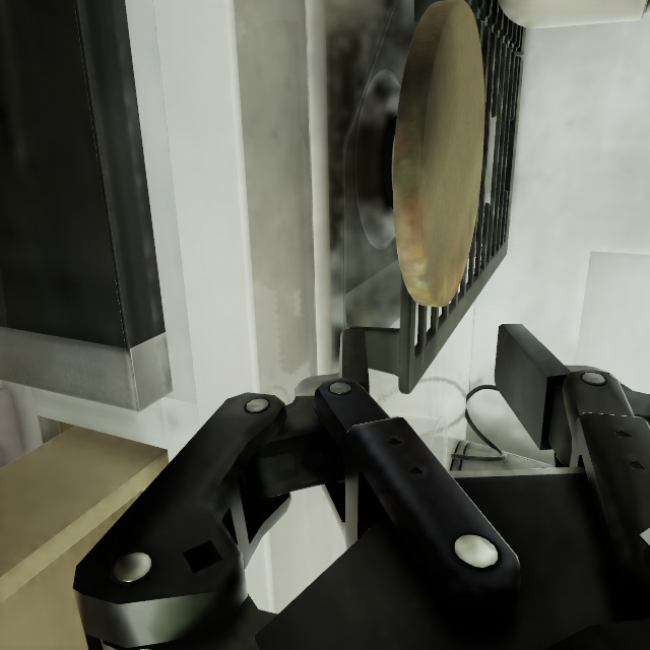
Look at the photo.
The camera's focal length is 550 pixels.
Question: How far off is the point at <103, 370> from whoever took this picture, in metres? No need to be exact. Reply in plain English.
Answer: From where the picture was taken, the point at <103, 370> is about 0.32 metres away.

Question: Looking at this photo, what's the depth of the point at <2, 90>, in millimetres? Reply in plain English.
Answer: The point at <2, 90> appears at a camera distance of 286 millimetres.

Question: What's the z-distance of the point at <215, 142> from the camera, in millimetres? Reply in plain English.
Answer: The point at <215, 142> is at a depth of 235 millimetres.

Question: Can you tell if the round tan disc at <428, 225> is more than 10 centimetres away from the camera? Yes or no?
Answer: Yes.

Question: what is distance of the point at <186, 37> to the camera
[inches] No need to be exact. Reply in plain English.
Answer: The camera sees the point at <186, 37> at a depth of 9 inches.

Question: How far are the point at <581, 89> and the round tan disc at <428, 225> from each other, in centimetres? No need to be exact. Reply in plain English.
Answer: From the point at <581, 89> to the round tan disc at <428, 225> it is 56 centimetres.

